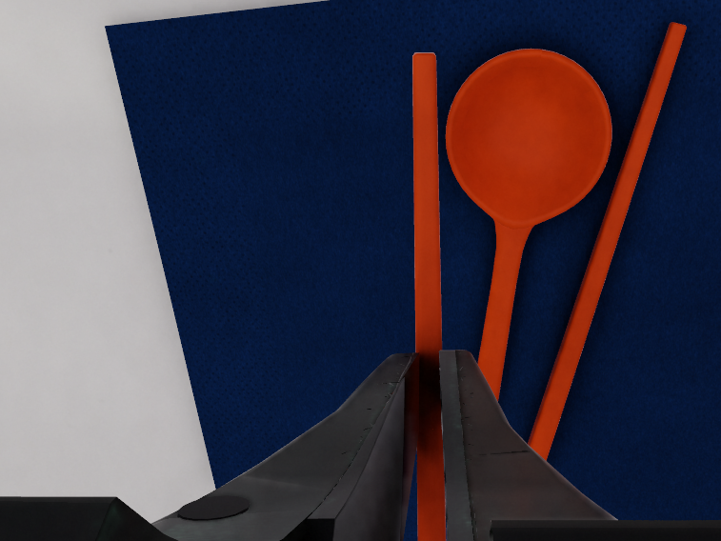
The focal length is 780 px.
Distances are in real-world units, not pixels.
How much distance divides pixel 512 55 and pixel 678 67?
4.3cm

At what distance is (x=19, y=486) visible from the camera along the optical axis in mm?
293

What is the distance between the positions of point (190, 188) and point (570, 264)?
0.11m

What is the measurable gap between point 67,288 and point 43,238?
0.02 meters

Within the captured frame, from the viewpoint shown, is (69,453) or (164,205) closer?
(164,205)

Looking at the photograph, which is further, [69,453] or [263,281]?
[69,453]

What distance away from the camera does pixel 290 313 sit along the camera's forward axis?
0.24m

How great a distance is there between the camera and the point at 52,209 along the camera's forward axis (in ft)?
0.82

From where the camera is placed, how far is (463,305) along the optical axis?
226 millimetres

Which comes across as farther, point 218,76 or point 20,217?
point 20,217

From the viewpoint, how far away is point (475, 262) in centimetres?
22.1

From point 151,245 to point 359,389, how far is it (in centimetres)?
14.3

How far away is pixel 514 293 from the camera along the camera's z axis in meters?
0.21

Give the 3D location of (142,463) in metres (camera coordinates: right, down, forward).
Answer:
(-0.074, 0.066, 0.277)

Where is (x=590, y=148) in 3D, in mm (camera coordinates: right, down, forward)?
(59, -32, 195)

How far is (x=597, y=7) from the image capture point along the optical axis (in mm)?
190

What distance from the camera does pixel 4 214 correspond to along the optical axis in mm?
254
